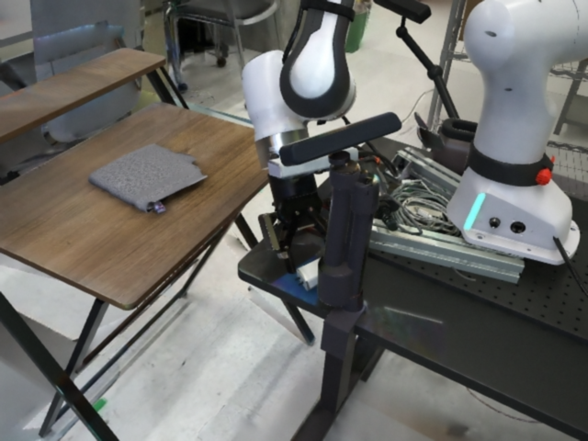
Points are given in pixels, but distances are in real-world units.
[INFO] range the spot at pixel column 526, row 417 to the spot at pixel column 296, row 261: 3 ft
[INFO] the gray towel near column 153, row 181 camera distance: 4 ft
[INFO] farther from lens, the spot at pixel column 145, row 142 or the spot at pixel column 526, row 417: The spot at pixel column 526, row 417
[INFO] distance from camera to the spot at pixel column 326, row 400: 5 ft
[INFO] more distant: the spot at pixel column 282, row 185 or the spot at pixel column 226, row 401: The spot at pixel column 226, row 401
